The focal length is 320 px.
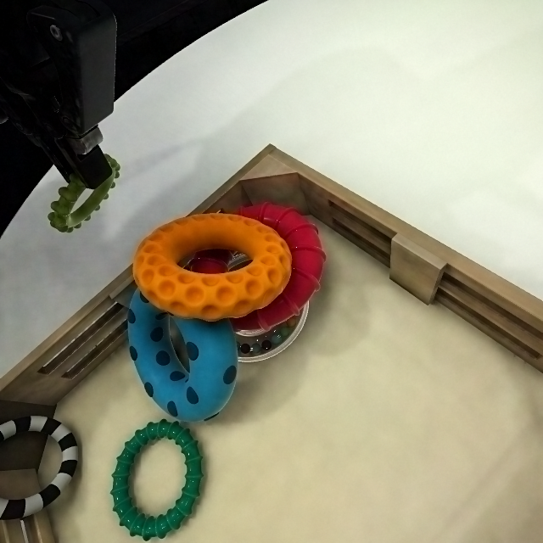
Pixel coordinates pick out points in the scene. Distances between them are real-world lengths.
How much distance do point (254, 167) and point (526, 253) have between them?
0.635 ft

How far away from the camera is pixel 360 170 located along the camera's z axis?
27.8 centimetres

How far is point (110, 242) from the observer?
33.0 cm

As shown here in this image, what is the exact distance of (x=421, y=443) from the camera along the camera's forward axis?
17.5 cm

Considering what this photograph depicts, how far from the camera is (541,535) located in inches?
5.77

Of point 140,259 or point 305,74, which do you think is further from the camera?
point 305,74

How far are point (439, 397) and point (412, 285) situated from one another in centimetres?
6.7

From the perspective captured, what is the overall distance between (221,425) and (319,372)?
0.243 feet

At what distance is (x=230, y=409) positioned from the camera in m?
0.214

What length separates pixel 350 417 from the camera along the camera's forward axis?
0.626ft

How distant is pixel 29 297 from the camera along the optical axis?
32.7 centimetres

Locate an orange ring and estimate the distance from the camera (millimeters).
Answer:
[216, 232], 200 millimeters

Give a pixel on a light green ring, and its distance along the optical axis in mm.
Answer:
[75,187], 213 mm

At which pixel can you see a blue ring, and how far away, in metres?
(217, 350), 0.168 metres

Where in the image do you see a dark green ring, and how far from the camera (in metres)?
(141, 438), 0.211 metres

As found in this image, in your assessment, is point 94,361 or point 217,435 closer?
point 217,435

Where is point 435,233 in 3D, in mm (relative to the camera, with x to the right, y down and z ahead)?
(119, -27, 231)

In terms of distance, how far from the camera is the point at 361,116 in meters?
0.308

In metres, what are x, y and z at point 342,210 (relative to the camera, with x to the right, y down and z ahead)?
(0.050, -0.042, 0.223)

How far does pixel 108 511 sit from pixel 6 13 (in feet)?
0.901

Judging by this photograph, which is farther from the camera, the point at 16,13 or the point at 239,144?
the point at 239,144
